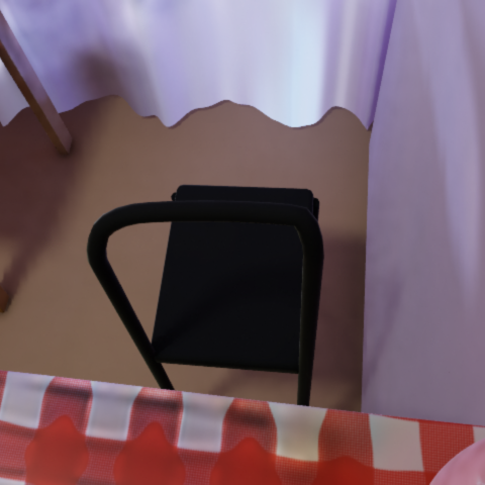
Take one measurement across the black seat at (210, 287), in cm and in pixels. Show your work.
Physical size ≈ 20.9 cm
Edges: (96, 276), (320, 299)
Size in the image = √((320 - 96)² + (299 - 276)²) = 225 px
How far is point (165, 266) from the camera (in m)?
0.877
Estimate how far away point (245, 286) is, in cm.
84.7
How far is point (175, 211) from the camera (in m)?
0.523
